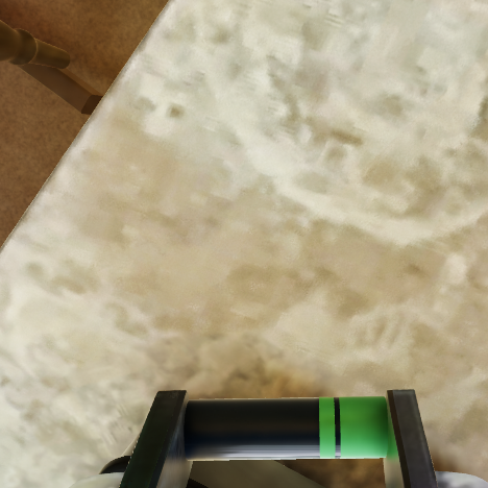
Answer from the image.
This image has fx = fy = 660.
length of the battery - 0.047 meters
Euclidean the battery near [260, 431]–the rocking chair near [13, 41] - 0.530 meters
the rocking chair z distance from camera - 0.570 meters
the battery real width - 0.014 meters
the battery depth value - 0.152 meters
